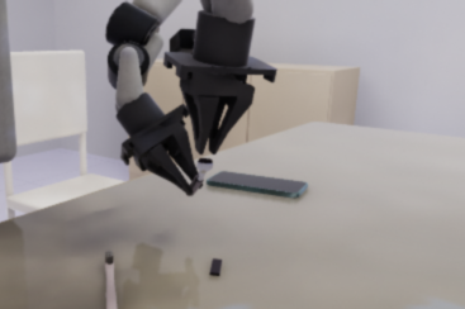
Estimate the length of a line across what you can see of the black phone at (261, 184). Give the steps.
True span ≈ 17.3 cm
Opposite edges: (209, 177), (305, 190)
Span in the image = √((305 - 209)² + (190 - 177)²) = 97 px
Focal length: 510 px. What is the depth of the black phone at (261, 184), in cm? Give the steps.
Depth = focal length · true span / span in the image = 510 · 17.3 / 97 = 91.0 cm
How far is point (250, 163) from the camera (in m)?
1.08
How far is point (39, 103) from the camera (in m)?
1.83
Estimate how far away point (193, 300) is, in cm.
52.6
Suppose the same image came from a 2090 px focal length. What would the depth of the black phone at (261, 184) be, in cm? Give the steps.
Depth = focal length · true span / span in the image = 2090 · 17.3 / 97 = 372.8 cm
